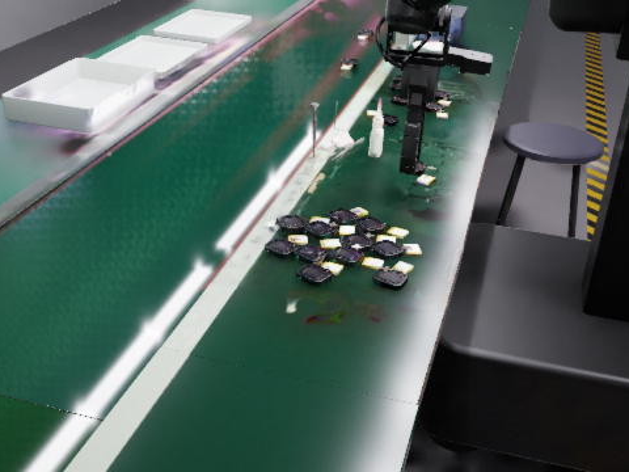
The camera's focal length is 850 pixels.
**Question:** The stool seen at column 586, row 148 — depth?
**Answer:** 2.3 m.

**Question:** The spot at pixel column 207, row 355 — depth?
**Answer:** 1.0 m.

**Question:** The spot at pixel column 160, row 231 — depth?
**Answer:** 1.3 m.

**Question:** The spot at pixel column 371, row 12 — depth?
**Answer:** 2.7 m.

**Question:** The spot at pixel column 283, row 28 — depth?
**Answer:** 2.5 m.

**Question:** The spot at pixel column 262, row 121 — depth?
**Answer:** 1.8 m.

